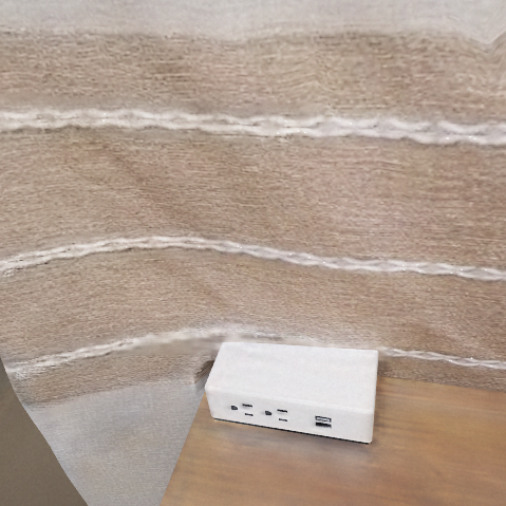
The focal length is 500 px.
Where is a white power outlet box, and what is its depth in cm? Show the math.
Position in the image: (266, 392)
Opposite edges: (204, 384), (374, 397)
Size in pixels = √((374 - 204)² + (397 - 384)²) = 170 px
True size ≈ 13.9 cm
Distance from the camera = focal length × true size / size in pixels = 500 × 13.9 / 170 = 40.9 cm
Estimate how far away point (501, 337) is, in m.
0.384
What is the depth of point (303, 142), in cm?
30.1
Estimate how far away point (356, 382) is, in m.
0.405
